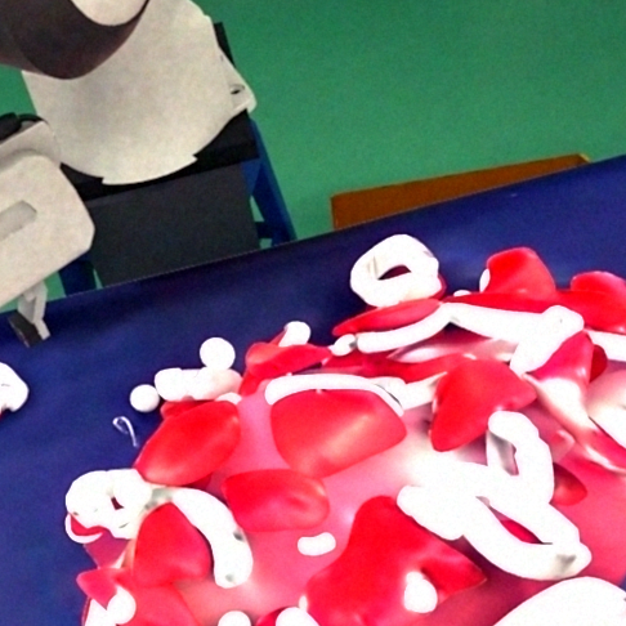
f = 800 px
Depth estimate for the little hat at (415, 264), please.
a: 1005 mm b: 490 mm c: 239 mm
b

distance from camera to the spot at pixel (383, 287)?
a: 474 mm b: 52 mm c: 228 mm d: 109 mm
a

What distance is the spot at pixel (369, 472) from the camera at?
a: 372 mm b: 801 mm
a

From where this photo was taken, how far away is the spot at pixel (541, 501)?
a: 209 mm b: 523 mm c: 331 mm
c

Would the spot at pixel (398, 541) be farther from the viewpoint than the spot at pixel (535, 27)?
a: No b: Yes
a

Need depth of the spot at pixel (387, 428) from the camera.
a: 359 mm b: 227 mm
a

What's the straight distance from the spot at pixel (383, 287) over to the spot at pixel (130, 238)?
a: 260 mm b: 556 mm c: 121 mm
a

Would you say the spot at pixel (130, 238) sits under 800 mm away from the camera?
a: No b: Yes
b

